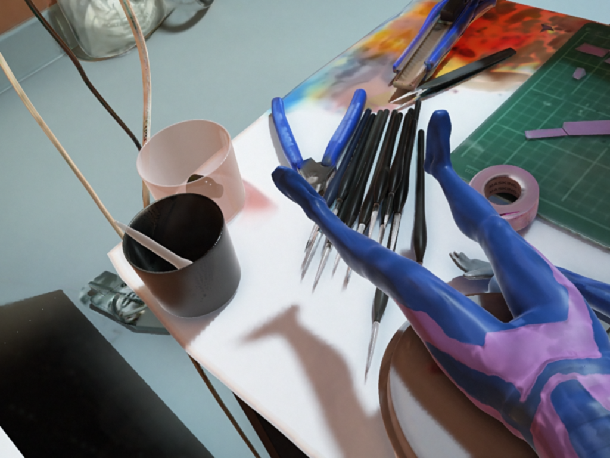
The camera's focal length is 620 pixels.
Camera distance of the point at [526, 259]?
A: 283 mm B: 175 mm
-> A
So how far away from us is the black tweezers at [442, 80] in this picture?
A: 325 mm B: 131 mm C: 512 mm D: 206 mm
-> C
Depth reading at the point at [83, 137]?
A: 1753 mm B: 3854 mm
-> A
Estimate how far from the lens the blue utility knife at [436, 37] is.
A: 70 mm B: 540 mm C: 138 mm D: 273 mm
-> B
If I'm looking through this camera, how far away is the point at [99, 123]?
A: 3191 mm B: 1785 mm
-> B
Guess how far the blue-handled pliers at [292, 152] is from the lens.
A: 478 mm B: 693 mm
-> A
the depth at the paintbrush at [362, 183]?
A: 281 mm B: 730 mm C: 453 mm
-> C
